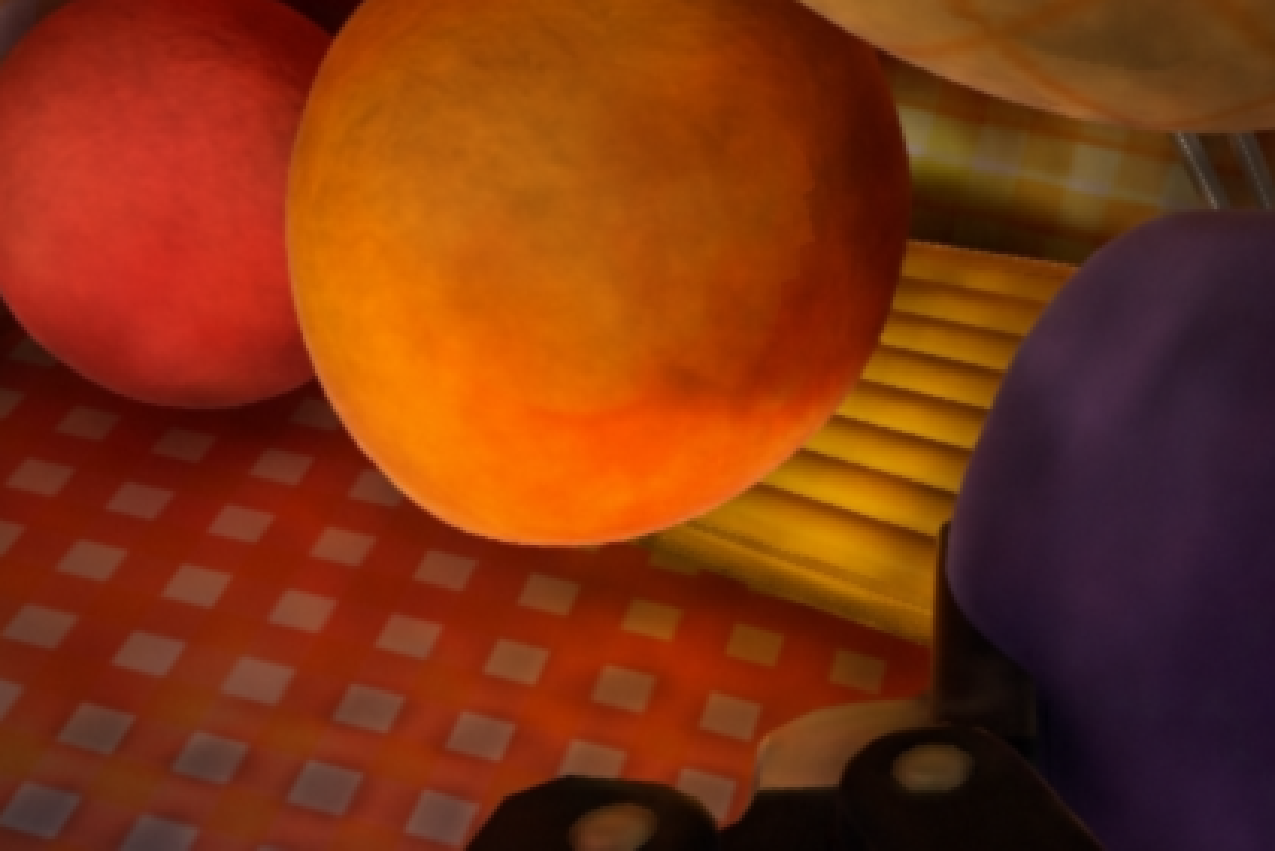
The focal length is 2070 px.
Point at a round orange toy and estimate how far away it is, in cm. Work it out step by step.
Location: (661, 222)
Edge pixels: (333, 40), (831, 414)
Size in the image = √((831 − 333)² + (414 − 40)²) = 623 px
Actual size ≈ 5.3 cm
Distance from the camera = focal length × actual size ÷ size in the image = 2070 × 5.3 ÷ 623 = 17.6 cm
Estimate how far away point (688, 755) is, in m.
0.195
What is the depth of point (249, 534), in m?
0.209
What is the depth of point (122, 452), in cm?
21.6
